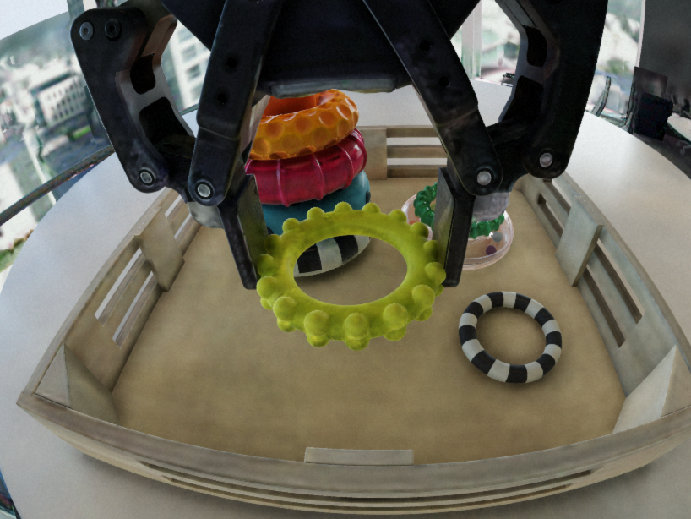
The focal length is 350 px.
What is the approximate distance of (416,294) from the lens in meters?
0.104

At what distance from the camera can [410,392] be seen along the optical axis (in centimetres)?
15.9

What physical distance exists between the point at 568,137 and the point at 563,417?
5.24 inches

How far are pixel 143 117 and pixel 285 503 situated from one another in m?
0.149

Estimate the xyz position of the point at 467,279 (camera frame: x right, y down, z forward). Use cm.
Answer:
(7.8, 1.3, 21.3)

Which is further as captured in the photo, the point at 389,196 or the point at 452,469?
the point at 389,196

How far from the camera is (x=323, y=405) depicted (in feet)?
0.513

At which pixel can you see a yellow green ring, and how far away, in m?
(292, 244), 0.128 m

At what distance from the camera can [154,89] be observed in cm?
8.7

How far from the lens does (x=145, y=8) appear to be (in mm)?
64

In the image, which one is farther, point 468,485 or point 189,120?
point 189,120

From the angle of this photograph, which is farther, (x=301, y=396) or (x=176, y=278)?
(x=176, y=278)

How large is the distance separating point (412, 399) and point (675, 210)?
14.63 inches

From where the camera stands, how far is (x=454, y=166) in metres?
0.086

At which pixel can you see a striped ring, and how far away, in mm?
[548, 357], 153 mm

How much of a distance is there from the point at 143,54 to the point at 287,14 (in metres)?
0.045

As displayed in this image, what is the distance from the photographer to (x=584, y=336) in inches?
6.64

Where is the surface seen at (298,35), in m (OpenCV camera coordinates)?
(-0.010, -0.050, 0.067)

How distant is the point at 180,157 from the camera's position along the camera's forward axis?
9.2 cm
